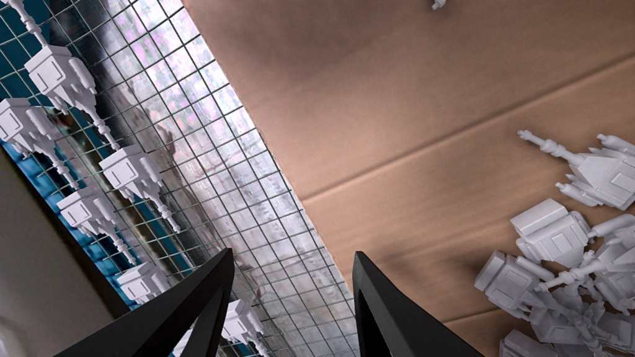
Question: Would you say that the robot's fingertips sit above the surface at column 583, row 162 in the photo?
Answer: No

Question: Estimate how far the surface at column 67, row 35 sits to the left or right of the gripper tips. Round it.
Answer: 15 cm to the left

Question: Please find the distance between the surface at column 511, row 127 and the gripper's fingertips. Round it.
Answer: Roughly 13 cm

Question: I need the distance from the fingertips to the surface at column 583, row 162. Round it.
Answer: Roughly 15 cm

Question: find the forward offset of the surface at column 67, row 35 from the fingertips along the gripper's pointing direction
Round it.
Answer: Roughly 11 cm

